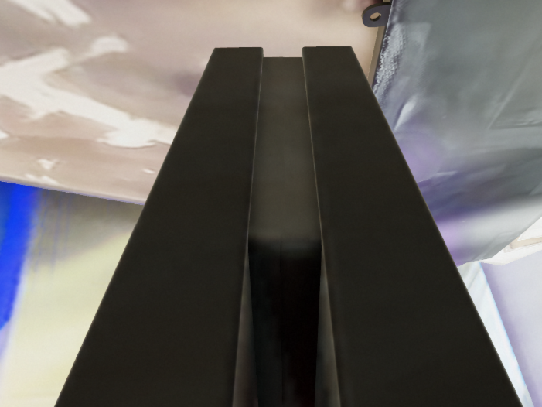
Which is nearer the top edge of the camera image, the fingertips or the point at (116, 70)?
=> the point at (116, 70)
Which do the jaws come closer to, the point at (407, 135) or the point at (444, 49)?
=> the point at (444, 49)
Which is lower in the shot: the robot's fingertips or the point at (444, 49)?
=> the robot's fingertips
